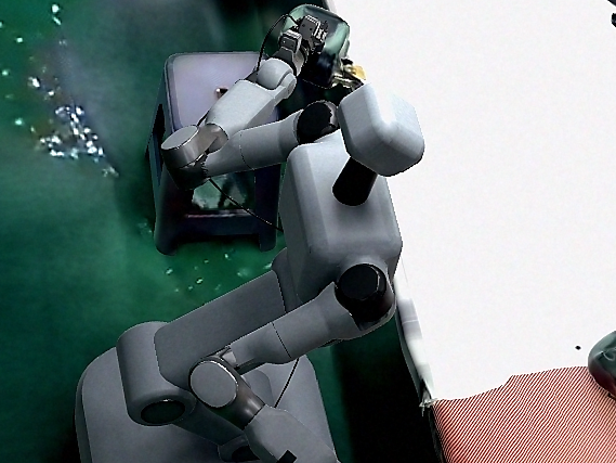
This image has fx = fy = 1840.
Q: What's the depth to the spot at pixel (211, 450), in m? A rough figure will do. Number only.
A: 4.3
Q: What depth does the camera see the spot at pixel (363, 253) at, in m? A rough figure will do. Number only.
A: 3.6
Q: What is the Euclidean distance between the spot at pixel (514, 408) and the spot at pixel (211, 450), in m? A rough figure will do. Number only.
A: 0.8
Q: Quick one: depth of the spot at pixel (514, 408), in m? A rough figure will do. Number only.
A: 4.1
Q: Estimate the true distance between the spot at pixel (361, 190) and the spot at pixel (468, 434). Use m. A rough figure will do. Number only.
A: 0.7
